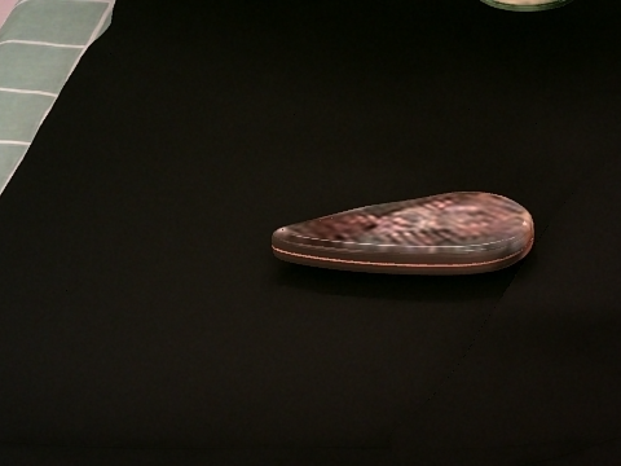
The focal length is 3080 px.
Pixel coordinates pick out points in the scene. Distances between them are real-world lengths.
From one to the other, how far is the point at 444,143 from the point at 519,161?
3.1 cm

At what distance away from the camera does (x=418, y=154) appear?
1.132 m

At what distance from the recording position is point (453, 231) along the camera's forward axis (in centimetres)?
105.6

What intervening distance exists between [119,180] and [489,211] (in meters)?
0.146

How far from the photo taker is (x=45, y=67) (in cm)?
121.2

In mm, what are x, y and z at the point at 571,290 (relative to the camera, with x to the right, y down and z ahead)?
(88, 20, 1046)

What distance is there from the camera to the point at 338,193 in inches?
43.79

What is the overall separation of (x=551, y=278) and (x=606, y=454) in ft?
0.387

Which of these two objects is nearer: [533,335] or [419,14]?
[533,335]

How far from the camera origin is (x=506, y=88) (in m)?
1.168

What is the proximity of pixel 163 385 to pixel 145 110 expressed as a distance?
0.186 meters

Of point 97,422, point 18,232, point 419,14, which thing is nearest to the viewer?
point 97,422

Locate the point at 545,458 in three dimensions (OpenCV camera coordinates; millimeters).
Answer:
(73, 70, 959)

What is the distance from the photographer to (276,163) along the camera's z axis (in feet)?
3.716

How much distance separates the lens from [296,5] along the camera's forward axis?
1.237 metres

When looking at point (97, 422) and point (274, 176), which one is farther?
point (274, 176)

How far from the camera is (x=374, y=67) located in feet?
3.903

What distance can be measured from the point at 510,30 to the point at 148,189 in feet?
0.572

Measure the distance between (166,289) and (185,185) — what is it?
70mm

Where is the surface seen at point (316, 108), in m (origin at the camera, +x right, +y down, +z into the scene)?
(0.002, -0.047, 1.166)

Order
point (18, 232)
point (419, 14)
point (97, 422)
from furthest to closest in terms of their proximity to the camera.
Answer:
point (419, 14) > point (18, 232) > point (97, 422)

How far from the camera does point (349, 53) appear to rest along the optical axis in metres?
1.201

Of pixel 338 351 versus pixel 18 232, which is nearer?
pixel 338 351
